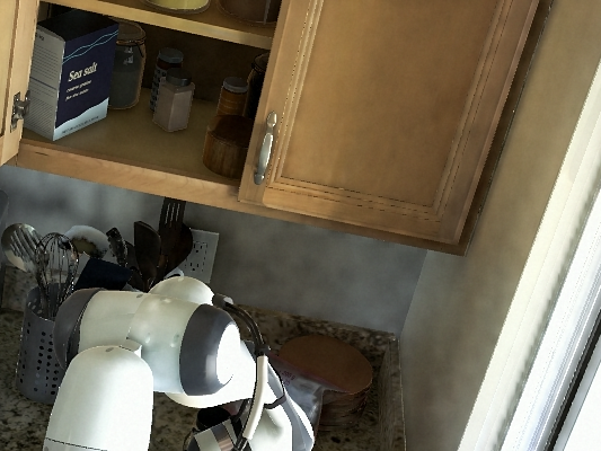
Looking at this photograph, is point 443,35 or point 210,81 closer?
point 443,35

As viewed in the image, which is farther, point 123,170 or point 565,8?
point 123,170

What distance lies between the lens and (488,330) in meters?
1.792

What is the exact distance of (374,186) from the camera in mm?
1960

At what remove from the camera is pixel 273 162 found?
76.09 inches

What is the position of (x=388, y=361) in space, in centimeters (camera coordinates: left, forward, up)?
(-16.7, 242.3, -25.8)

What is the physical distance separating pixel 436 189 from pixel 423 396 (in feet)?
1.279

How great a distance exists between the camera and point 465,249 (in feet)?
6.651

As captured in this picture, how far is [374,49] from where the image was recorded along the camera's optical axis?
1.845m

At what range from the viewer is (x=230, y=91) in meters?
2.049

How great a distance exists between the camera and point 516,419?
5.843 ft

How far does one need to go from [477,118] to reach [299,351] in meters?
0.698

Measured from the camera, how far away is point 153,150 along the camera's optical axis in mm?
2036

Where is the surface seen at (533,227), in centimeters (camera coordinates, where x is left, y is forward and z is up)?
(-30.6, 166.7, -0.2)

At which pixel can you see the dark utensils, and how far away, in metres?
[146, 257], 2.269 metres

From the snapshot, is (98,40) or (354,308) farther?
(354,308)

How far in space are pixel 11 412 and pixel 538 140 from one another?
1.040 meters

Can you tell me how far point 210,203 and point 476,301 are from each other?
17.31 inches

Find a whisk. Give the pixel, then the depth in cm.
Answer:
(51, 318), 221.1 cm
